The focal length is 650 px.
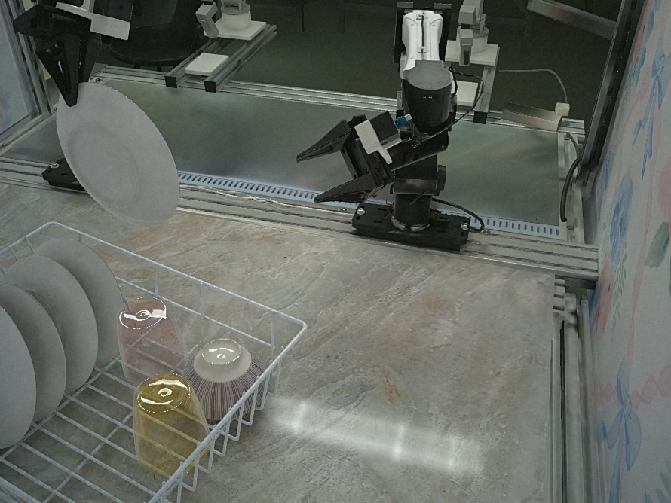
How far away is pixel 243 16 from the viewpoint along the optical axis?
1809 mm

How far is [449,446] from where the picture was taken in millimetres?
781

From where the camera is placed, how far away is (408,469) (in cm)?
75.5

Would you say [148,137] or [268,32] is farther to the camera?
[268,32]

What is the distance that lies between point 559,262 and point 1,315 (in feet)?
2.691

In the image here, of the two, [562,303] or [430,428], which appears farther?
[562,303]

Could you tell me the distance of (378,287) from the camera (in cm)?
101.9

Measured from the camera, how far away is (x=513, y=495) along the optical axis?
72.8 cm

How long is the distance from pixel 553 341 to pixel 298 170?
615mm

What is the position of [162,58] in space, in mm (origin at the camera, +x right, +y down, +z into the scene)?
(-602, -673, 2269)

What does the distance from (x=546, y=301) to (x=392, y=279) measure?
24.1 centimetres

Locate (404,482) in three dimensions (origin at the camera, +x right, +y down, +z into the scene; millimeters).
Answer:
(79, 265, 742)

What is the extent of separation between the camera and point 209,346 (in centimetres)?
79.9

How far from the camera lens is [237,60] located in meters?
1.715

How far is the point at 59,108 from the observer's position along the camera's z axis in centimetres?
81.2

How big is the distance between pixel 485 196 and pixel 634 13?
1.292 feet

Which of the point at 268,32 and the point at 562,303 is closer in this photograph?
the point at 562,303
